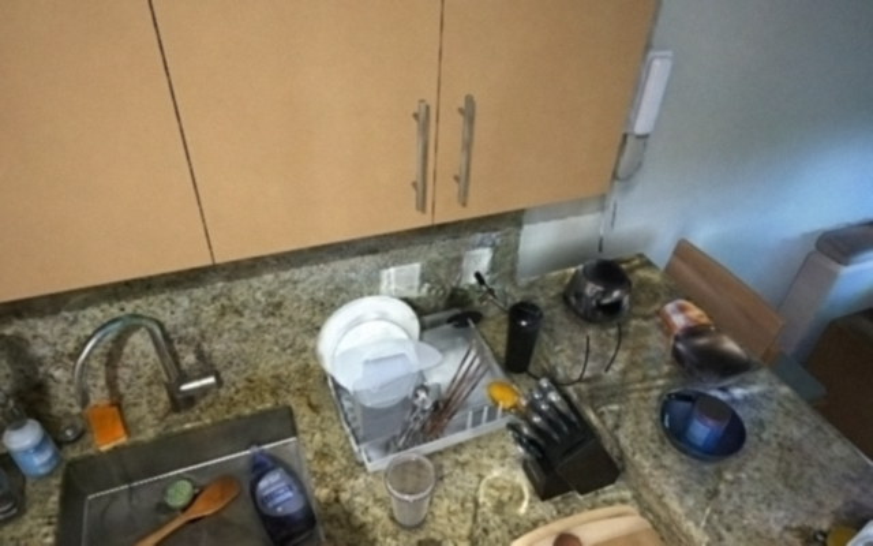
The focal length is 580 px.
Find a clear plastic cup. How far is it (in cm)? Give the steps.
Pixel: (416, 474)
Endpoints: (410, 452), (410, 529)
Apparent size = 529 − 452 = 77 px
Physical size ≈ 16.8 cm
Distance = focal length × physical size / apparent size = 580 × 16.8 / 77 = 126.5 cm
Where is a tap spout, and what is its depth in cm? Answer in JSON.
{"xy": [180, 406], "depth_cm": 143.7}
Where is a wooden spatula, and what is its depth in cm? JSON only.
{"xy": [213, 500], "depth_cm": 142.9}
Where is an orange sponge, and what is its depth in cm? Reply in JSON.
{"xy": [115, 434], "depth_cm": 135.7}
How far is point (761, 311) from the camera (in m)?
1.577
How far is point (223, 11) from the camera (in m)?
0.756
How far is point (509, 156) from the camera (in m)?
1.065
